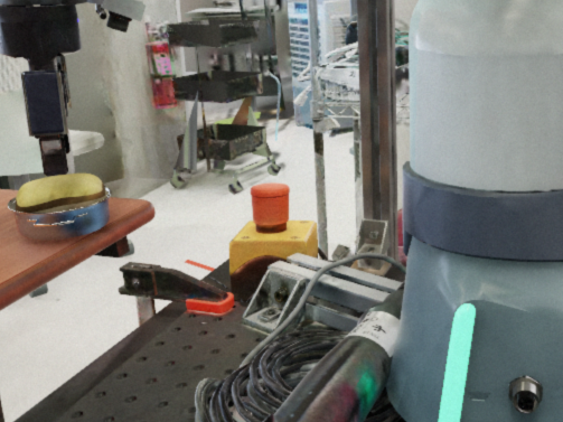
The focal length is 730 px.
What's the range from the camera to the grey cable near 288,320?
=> ~23.6 inches
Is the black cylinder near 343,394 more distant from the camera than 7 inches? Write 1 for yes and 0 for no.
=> 1
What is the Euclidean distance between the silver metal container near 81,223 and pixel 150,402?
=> ~11.2 inches
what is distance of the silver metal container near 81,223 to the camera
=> ~30.5 inches
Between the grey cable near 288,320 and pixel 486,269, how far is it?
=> ~10.4 inches
